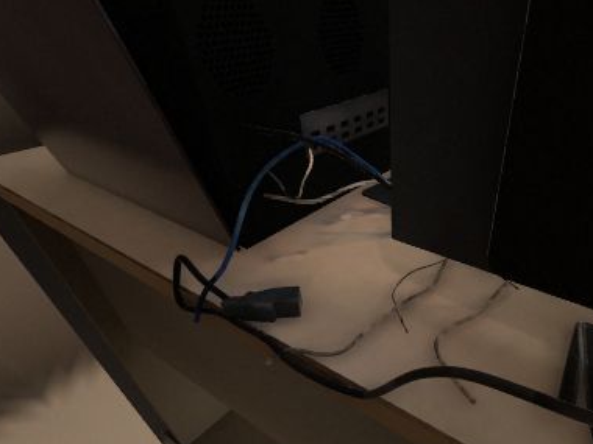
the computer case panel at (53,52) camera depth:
41.1 cm.
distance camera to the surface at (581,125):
15.9 cm.
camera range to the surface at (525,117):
17.7 cm.
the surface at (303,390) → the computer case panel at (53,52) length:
36.8 cm.
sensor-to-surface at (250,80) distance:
38.6 cm.
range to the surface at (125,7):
38.0 cm.
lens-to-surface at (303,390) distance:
43.6 cm.
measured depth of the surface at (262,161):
41.2 cm.
